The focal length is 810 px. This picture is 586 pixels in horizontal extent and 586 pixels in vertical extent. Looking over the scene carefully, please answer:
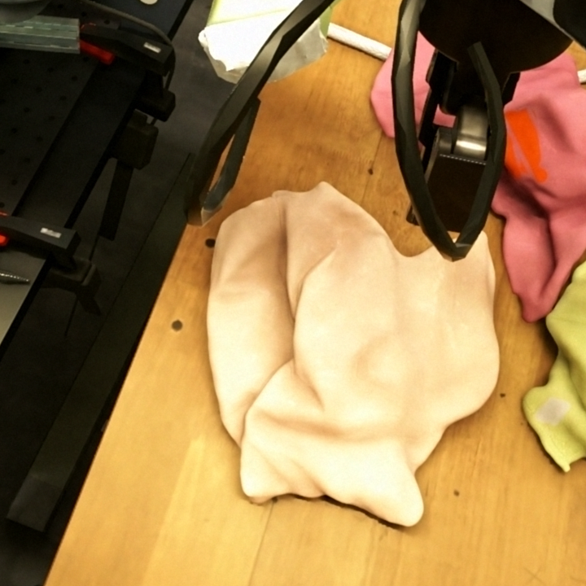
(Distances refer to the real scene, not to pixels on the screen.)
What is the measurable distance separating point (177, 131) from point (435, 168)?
1491 millimetres

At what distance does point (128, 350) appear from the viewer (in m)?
1.54

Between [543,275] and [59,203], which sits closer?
[543,275]

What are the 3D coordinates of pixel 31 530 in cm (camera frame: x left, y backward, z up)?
(45.6, -145.6, -41.3)

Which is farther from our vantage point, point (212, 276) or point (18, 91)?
point (18, 91)

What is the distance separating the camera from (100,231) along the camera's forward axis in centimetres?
91.9

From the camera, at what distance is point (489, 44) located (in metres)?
0.30

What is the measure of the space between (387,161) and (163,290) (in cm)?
24.1

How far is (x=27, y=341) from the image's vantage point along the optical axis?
5.143 feet

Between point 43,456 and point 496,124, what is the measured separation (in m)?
1.35

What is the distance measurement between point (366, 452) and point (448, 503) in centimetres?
8.3

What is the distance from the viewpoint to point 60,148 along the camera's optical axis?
792 mm

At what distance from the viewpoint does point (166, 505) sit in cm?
63.6

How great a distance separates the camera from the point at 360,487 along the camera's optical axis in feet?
2.04

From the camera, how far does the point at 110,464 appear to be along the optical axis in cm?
64.3

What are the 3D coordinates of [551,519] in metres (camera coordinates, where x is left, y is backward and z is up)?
(-0.208, -0.658, -0.182)

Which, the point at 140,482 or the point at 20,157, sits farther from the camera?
the point at 20,157
